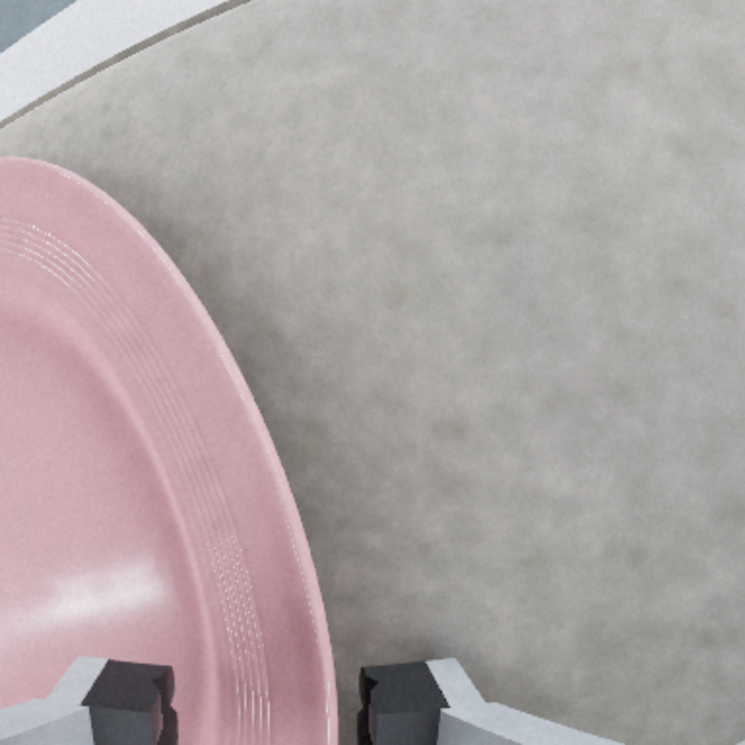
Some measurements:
In the pointing direction, the distance still to close between the jaws and point (324,524) is 1 cm.
With respect to the gripper tips, the lateral displacement of point (324,524) is 1 cm to the right.
Aligning the claw with point (206,88) in the gripper's own frame takes 1 cm to the left and 11 cm up.
